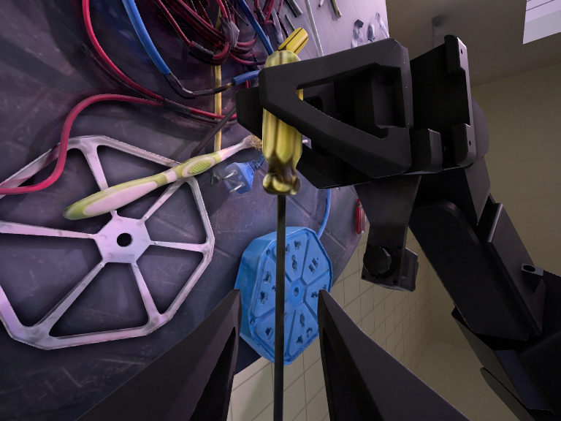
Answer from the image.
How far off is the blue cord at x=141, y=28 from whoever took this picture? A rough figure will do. 16 centimeters.
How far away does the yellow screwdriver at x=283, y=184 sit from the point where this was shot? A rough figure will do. 10 centimeters.
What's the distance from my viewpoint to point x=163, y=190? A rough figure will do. 21 centimeters.
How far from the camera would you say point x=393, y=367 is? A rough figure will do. 6 centimeters.
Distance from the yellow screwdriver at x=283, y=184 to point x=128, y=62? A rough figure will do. 17 centimeters.
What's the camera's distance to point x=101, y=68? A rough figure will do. 17 centimeters.
